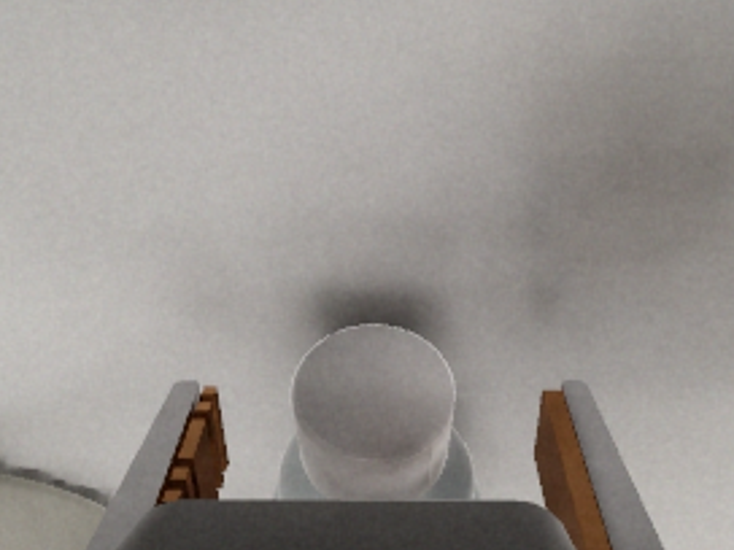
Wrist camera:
- the point at (271, 389) z-depth (inches): 6.1
- estimated depth of the point at (95, 198) (inches): 4.5
- depth of the point at (697, 446) (inches): 6.7
- distance from camera to the point at (465, 341) (inches): 5.5
- camera range to the point at (265, 219) (inches): 4.6
- the point at (559, 454) depth (inches): 4.0
- the point at (195, 430) distance from lens (inches): 4.2
